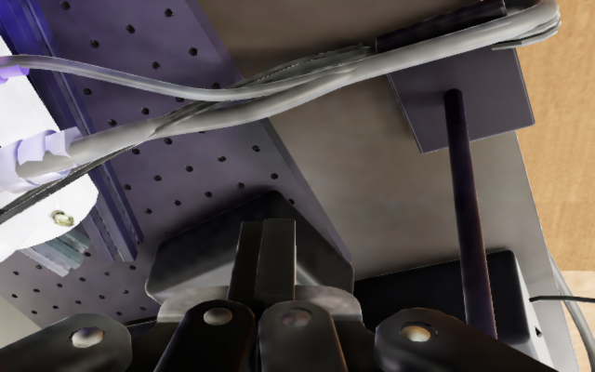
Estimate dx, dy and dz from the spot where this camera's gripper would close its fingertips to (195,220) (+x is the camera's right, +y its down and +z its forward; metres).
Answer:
(-0.067, 0.008, 0.305)

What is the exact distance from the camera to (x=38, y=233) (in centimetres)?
39.6

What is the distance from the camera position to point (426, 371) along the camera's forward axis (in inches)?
3.35

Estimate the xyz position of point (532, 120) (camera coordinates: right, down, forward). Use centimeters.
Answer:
(13.3, -3.7, 35.4)

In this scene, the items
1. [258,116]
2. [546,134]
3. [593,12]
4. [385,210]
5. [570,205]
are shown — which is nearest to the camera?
[258,116]

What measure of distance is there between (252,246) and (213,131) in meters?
0.270

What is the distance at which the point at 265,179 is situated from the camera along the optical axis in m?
0.414

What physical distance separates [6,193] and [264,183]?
0.157 m

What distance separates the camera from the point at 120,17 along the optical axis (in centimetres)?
33.9

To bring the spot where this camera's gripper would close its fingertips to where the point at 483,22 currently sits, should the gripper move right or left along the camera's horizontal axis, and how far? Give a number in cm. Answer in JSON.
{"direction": "right", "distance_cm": 10.1}

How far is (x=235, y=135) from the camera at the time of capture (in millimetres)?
389

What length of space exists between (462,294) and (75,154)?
0.288 m

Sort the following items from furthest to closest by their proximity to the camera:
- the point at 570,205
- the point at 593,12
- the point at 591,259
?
1. the point at 591,259
2. the point at 570,205
3. the point at 593,12

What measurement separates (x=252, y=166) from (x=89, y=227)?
0.121m

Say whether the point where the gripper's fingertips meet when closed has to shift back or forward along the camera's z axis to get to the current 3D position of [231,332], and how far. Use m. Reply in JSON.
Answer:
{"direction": "back", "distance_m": 0.051}

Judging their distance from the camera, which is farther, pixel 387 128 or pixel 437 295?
pixel 437 295

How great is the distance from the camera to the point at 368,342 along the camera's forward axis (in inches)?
3.90

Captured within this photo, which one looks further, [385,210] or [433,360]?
[385,210]

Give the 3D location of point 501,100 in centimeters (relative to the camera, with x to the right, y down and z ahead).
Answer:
(11.4, -4.7, 34.7)

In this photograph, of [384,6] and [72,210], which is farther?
[72,210]

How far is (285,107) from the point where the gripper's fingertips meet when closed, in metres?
0.196

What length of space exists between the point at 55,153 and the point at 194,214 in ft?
0.595

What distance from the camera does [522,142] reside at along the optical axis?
1355mm

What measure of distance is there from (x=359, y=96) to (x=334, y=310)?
279 millimetres

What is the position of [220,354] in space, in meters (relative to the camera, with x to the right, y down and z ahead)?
(-0.011, 0.024, 0.088)

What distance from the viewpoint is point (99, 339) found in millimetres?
91

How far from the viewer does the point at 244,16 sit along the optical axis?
0.345 m
